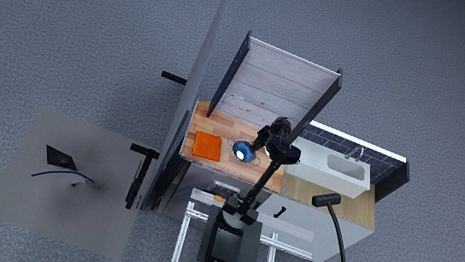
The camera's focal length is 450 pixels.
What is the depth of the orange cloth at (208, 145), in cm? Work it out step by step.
Actual size: about 10.1 cm
Opposite edges: (194, 142), (220, 149)
Size in the image = sqrt((220 - 194)^2 + (149 - 142)^2) = 27 px
Distance = focal length * actual size / size in the image = 450 * 10.1 / 27 = 168.3 cm
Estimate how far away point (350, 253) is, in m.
2.294
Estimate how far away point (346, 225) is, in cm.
183.2
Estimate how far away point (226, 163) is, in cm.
163.9
